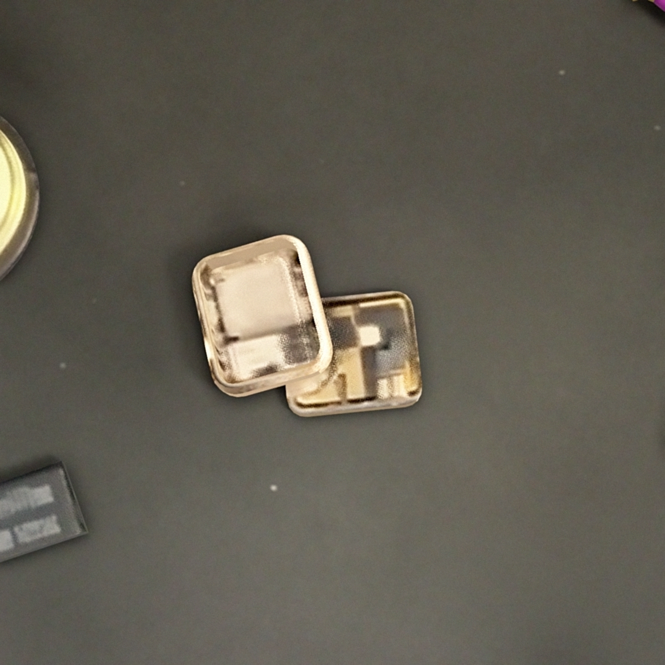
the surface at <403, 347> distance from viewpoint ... 374 mm
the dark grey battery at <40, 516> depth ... 361 mm
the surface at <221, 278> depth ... 379 mm
